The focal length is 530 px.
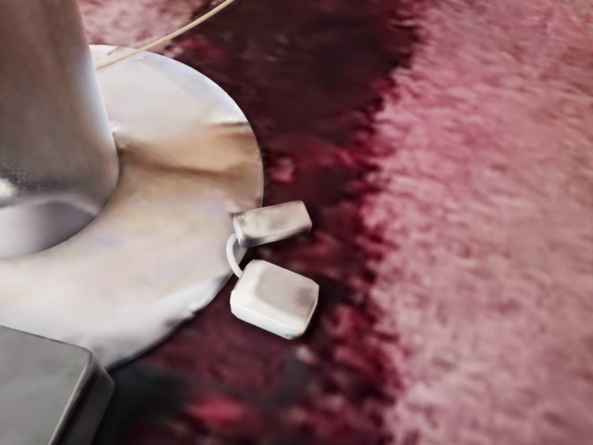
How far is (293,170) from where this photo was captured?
520 mm

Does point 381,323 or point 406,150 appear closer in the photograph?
point 381,323

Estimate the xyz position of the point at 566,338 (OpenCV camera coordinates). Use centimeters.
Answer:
(21.9, 9.4, 43.1)

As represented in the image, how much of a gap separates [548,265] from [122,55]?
0.483 metres

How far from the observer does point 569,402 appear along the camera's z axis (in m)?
0.402

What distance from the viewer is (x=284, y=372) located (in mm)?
408

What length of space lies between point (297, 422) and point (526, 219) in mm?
281

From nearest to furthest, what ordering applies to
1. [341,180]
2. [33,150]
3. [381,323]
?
[33,150] → [381,323] → [341,180]

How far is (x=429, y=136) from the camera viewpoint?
551mm

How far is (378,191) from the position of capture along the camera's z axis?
508 mm

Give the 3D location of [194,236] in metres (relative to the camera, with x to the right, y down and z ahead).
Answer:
(-0.088, 0.012, 0.459)

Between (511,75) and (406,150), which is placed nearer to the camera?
(406,150)

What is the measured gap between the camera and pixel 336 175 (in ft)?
1.699

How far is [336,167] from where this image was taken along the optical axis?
1.716 feet

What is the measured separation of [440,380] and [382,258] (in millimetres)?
112

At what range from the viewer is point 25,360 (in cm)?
32.8

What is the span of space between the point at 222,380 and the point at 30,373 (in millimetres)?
135
